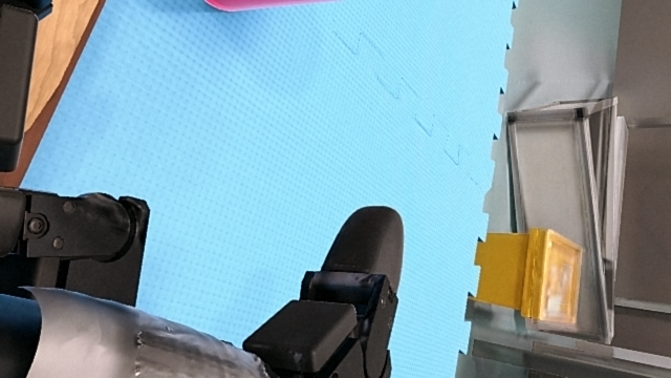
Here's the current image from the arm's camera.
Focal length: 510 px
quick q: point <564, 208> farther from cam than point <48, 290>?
Yes

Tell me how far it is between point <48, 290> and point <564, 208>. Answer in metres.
Around 1.68 metres

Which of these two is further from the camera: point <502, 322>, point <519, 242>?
Point <502, 322>

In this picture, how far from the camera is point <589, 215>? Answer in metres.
Around 1.52 metres

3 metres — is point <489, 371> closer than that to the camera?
Yes

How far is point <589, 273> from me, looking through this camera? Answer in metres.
Around 1.56 metres

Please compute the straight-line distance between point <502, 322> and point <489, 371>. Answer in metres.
Around 0.17 metres

